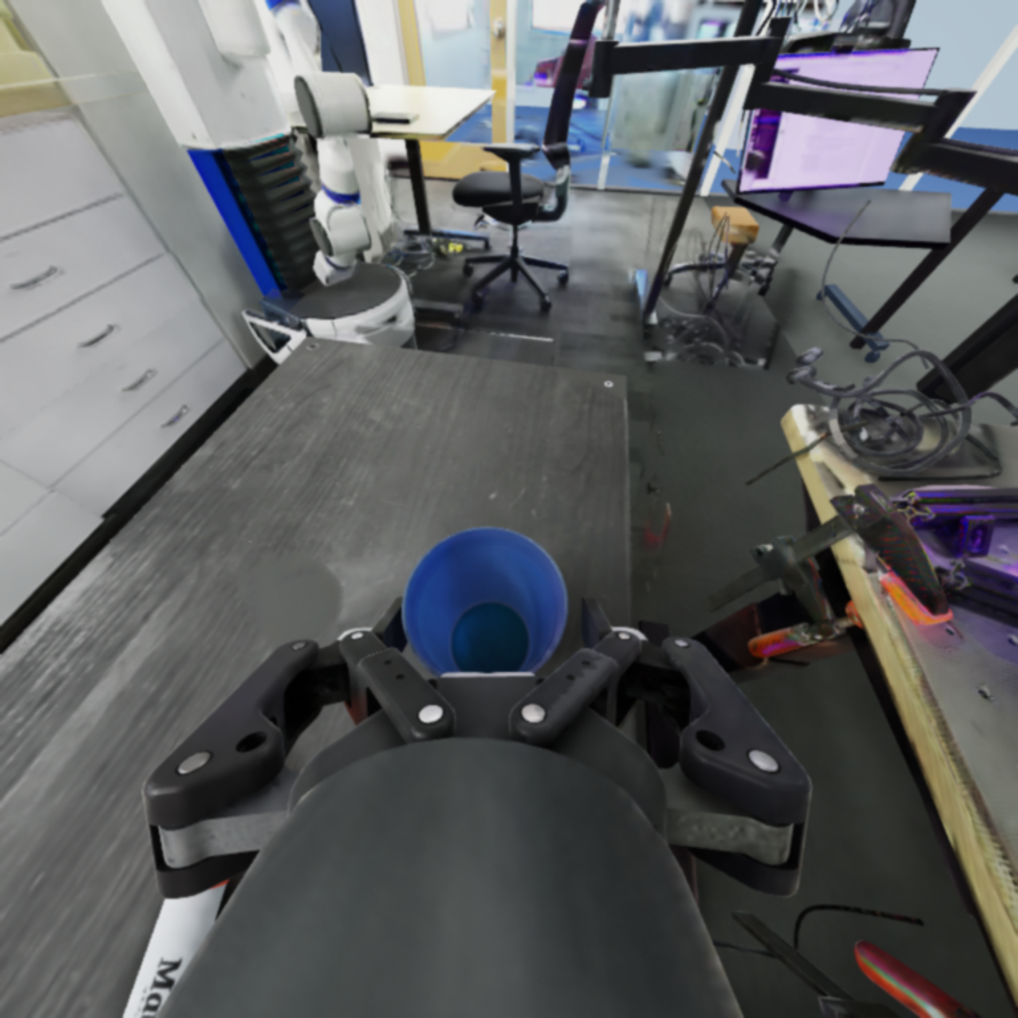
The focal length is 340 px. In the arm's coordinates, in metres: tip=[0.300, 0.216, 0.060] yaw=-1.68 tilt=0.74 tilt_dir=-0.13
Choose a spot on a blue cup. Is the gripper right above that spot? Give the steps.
Blue cup: pixel (497, 613)
Where the gripper would land: (497, 628)
Offset right in the picture ~ 0.000 m
Offset up in the picture ~ 0.010 m
Picture right, in the arm's axes = (cos(yaw), sin(yaw)) = (cos(-1.68), sin(-1.68)) = (-0.109, -0.994)
Picture up, in the arm's axes = (-sin(yaw), cos(yaw)) = (0.994, -0.109)
Move = offset right * picture right + offset up * picture up = 0.000 * (-0.109, -0.994) + 0.010 * (0.994, -0.109) = (0.010, -0.001) m
Target = tip + move = (0.300, 0.216) + (0.010, -0.001) = (0.310, 0.215) m
Length of the move = sqrt(0.010**2 + (-0.001)**2) = 0.010 m
Lined up (within 0.02 m)? 0.010 < 0.02, so yes
